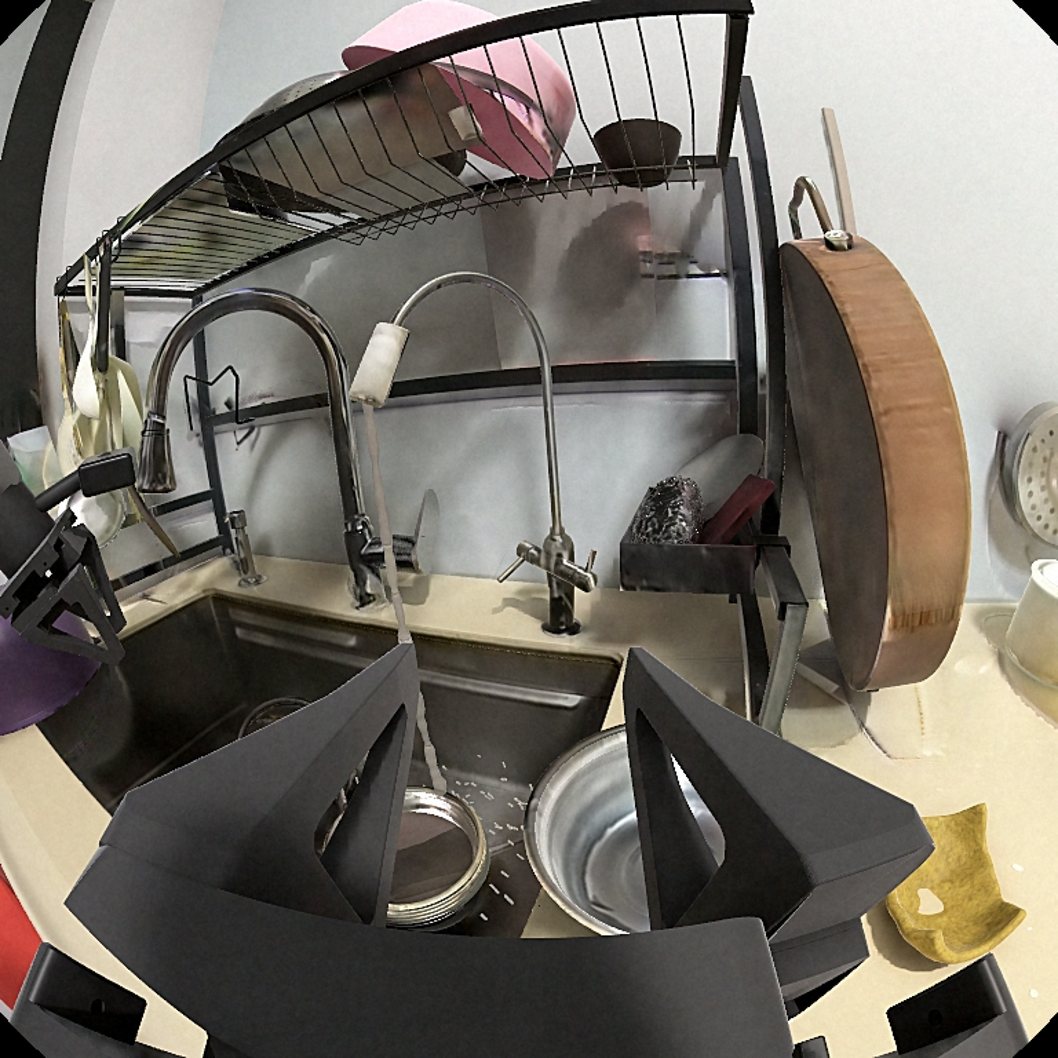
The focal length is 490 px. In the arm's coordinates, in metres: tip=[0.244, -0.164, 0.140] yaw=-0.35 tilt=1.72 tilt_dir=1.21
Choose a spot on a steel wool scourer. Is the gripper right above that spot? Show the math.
Steel wool scourer: pixel (679, 500)
Going straight down, the gripper lands at: (550, 968)
Gap right in the image ≈ 0.114 m
Gap up in the image ≈ 0.248 m
Image right, in the arm's axes = (cos(yaw), sin(yaw)) = (cos(-0.35), sin(-0.35)) = (0.939, -0.343)
Image up, in the arm's axes = (-sin(yaw), cos(yaw)) = (0.343, 0.939)
Move = gap right × image right + gap up × image up = 0.114 × (0.939, -0.343) + 0.248 × (0.343, 0.939) = (0.192, 0.194) m
Goal = tip + move = (0.244, -0.164) + (0.192, 0.194) = (0.436, 0.030) m
Length of the move = √(0.192² + 0.194²) = 0.273 m
Lined up (within 0.02 m)? 0.273 ≥ 0.02, so no
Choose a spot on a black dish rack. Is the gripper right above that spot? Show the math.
Black dish rack: pixel (367, 75)
Going straight down, the gripper lands at: (550, 968)
Gap right in the image ≈ -0.088 m
Gap up in the image ≈ 0.206 m
Image right, in the arm's axes = (cos(yaw), sin(yaw)) = (cos(-0.35), sin(-0.35)) = (0.939, -0.343)
Image up, in the arm's axes = (-sin(yaw), cos(yaw)) = (0.343, 0.939)
Move = gap right × image right + gap up × image up = -0.088 × (0.939, -0.343) + 0.206 × (0.343, 0.939) = (-0.012, 0.224) m
Goal = tip + move = (0.244, -0.164) + (-0.012, 0.224) = (0.232, 0.060) m
Length of the move = √((-0.012)² + 0.224²) = 0.224 m
Lined up (within 0.02 m)? 0.224 ≥ 0.02, so no
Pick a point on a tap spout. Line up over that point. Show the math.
Tap spout: pixel (380, 368)
Going straight down, the gripper lands at: (550, 968)
Gap right in the image ≈ -0.088 m
Gap up in the image ≈ 0.220 m
Image right, in the arm's axes = (cos(yaw), sin(yaw)) = (cos(-0.35), sin(-0.35)) = (0.939, -0.343)
Image up, in the arm's axes = (-sin(yaw), cos(yaw)) = (0.343, 0.939)
Move = gap right × image right + gap up × image up = -0.088 × (0.939, -0.343) + 0.220 × (0.343, 0.939) = (-0.007, 0.237) m
Goal = tip + move = (0.244, -0.164) + (-0.007, 0.237) = (0.237, 0.073) m
Length of the move = √((-0.007)² + 0.237²) = 0.237 m
Lined up before moving (within 0.02 m)? 0.237 ≥ 0.02, so no
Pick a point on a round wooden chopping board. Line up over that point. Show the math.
Round wooden chopping board: pixel (878, 436)
Going straight down, the gripper lands at: (550, 968)
Gap right in the image ≈ 0.154 m
Gap up in the image ≈ 0.075 m
Image right, in the arm's axes = (cos(yaw), sin(yaw)) = (cos(-0.35), sin(-0.35)) = (0.939, -0.343)
Image up, in the arm's axes = (-sin(yaw), cos(yaw)) = (0.343, 0.939)
Move = gap right × image right + gap up × image up = 0.154 × (0.939, -0.343) + 0.075 × (0.343, 0.939) = (0.170, 0.018) m
Goal = tip + move = (0.244, -0.164) + (0.170, 0.018) = (0.414, -0.146) m
Length of the move = √(0.170² + 0.018²) = 0.171 m
Lined up before moving (within 0.02 m)? 0.171 ≥ 0.02, so no
